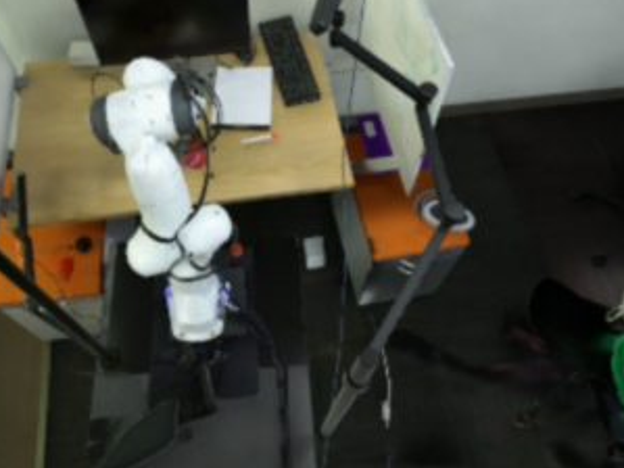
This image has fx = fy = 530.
Which has the lower depth value, the dark grey pointed panel located at (134,446) or the spot at pixel (261,67)? Tell me briefly.
Pretty sure it's the dark grey pointed panel located at (134,446).
the spot at pixel (558,245) or the spot at pixel (241,47) nearer to camera
Tell me briefly.
Going with the spot at pixel (241,47).
Give me the depth of the spot at pixel (186,320). No need to be exact. Tell me briefly.
Roughly 142 cm.
what is distance of the spot at pixel (155,30) to the camera
No need to be exact. Tell me briefly.
Maybe 168 cm.
How far away does the spot at pixel (147,153) sit from the point where this was shot? No need to be exact. Tell me briefly.
Close to 99 cm.
What depth does the camera see the spot at pixel (132,132) at? No need to be exact. Tell me briefly.
It's about 99 cm away.
